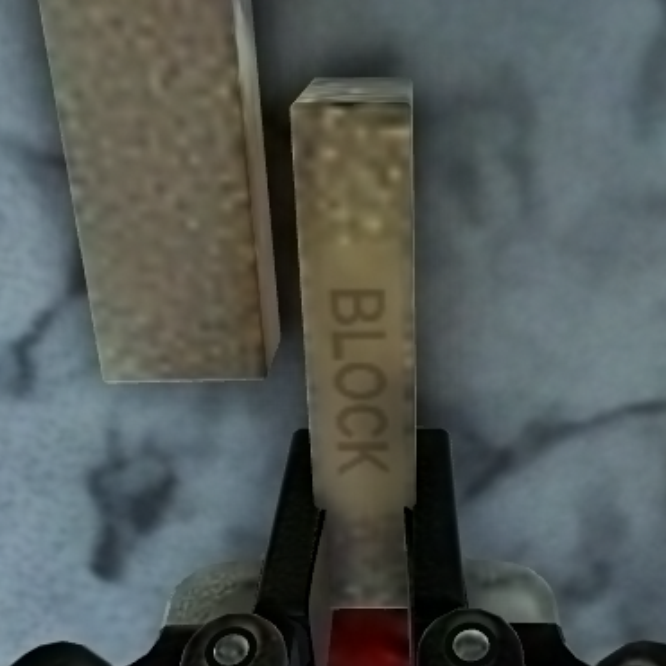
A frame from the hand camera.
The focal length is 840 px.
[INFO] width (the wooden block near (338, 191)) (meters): 0.015
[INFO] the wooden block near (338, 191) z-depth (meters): 0.103
